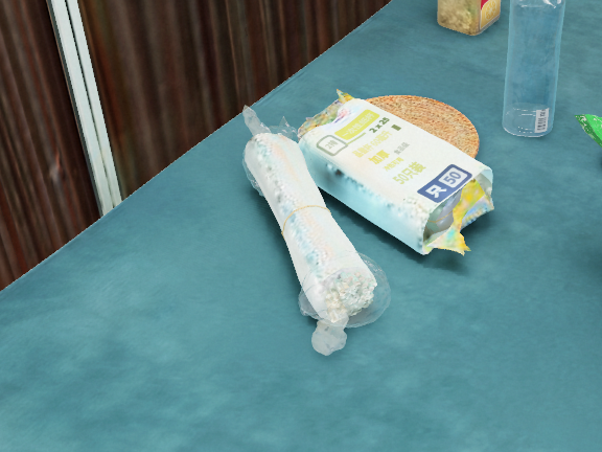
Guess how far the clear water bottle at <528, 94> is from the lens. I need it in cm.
102.2
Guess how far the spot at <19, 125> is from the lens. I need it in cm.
104.0
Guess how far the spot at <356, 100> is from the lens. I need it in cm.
102.3
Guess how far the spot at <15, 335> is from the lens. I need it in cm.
89.1
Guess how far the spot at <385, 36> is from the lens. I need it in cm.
122.2
